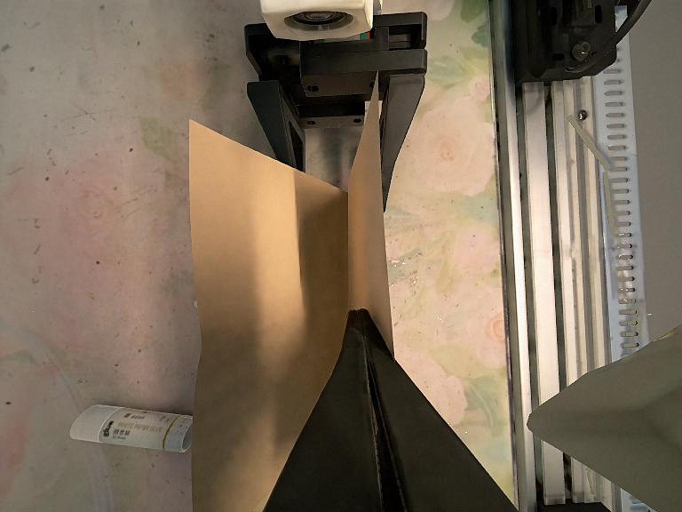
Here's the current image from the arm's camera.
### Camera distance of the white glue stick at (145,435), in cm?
18.4 centimetres

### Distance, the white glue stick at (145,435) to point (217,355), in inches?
7.3 inches

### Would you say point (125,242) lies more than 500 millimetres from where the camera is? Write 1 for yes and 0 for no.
0

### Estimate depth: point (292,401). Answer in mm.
132 millimetres

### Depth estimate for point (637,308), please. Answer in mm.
213 millimetres

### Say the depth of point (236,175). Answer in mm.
106 millimetres

